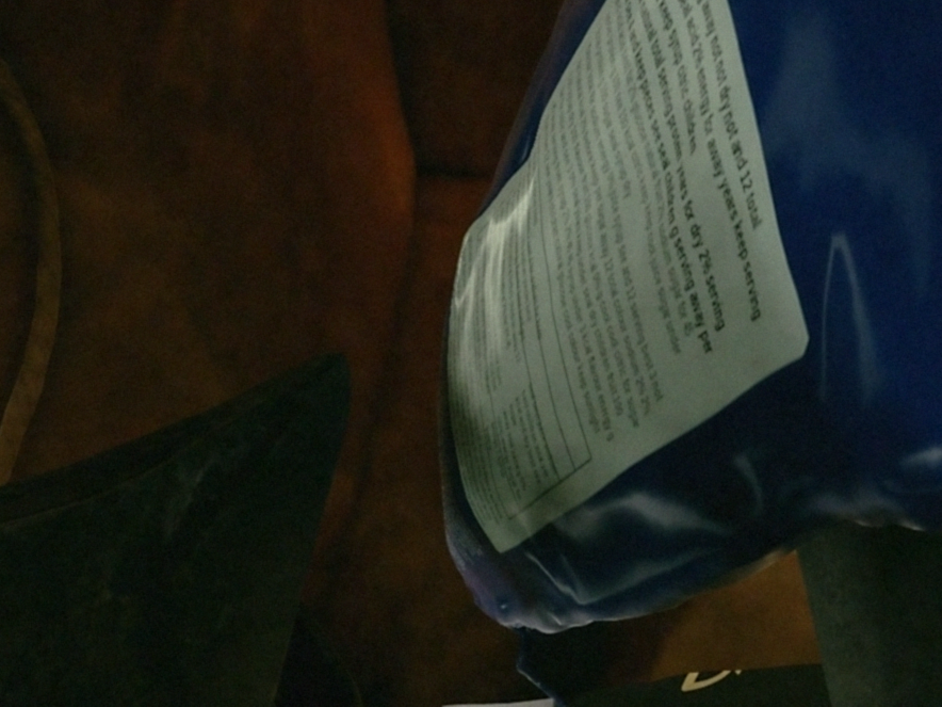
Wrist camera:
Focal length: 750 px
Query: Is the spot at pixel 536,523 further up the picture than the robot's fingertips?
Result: no
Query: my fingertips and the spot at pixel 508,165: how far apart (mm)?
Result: 38
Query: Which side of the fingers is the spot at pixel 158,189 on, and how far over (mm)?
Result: left 107
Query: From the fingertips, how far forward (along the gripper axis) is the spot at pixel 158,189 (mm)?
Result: 63
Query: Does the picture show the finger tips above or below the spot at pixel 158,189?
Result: below
